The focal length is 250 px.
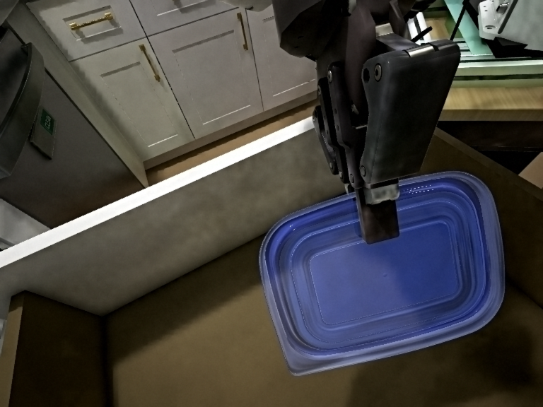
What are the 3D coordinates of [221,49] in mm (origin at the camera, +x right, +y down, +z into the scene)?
(-245, -760, 1223)

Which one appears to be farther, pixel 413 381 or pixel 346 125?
pixel 413 381

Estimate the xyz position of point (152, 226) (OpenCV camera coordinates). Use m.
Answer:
(-0.118, 0.023, 0.246)

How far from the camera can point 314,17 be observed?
119 millimetres

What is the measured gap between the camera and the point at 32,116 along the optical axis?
50.4cm

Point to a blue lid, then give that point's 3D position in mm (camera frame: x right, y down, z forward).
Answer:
(378, 301), at (73, 67, 170)

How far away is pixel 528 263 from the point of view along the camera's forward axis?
0.246 metres

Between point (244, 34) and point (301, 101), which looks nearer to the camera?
point (244, 34)

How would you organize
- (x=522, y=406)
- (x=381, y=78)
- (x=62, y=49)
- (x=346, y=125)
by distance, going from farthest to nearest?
(x=62, y=49) > (x=522, y=406) > (x=346, y=125) > (x=381, y=78)

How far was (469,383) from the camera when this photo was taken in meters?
0.227

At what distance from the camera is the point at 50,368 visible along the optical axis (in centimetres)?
21.5

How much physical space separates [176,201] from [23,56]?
0.847m

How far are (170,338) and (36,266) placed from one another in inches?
5.88

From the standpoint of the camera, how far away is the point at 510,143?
0.477 meters

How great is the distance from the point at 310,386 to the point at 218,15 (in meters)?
1.378

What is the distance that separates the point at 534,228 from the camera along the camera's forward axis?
227 millimetres

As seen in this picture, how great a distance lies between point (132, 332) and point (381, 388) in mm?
275

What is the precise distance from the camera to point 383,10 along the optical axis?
4.25 inches
